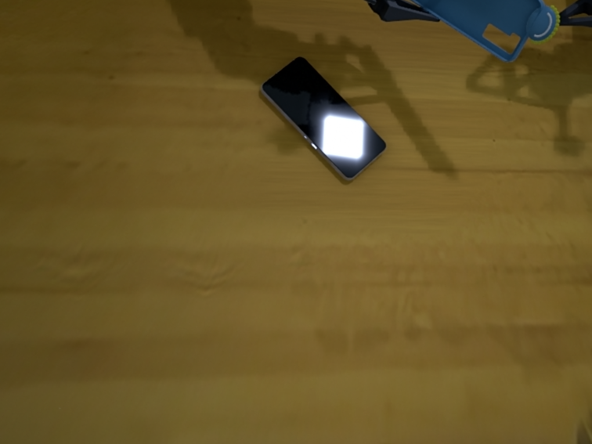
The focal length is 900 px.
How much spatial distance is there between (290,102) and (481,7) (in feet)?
0.831

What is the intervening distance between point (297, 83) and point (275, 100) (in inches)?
1.52

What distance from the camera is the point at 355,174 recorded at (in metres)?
1.098

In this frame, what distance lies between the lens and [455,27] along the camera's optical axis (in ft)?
3.493

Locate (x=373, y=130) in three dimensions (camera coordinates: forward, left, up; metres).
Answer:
(1.124, -0.098, 0.115)

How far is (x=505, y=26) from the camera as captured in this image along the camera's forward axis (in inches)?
40.56

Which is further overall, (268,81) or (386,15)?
(268,81)

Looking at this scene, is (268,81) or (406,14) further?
(268,81)

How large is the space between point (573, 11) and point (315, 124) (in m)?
0.359

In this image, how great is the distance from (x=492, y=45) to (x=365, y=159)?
20.3 centimetres

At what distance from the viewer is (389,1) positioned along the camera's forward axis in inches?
41.34

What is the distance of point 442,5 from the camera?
1.073 m

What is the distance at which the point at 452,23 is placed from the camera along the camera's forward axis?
106.9 centimetres

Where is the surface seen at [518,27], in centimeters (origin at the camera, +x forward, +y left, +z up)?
(102.2, -25.3, 22.2)

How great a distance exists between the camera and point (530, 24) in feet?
3.293

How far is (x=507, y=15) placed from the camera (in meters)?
1.027

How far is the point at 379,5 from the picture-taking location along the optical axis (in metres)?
1.052

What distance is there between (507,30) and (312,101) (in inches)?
9.82

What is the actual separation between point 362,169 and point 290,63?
0.163 metres

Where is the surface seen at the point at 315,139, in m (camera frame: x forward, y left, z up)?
(1.102, -0.025, 0.101)

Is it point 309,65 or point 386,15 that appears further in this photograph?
point 309,65
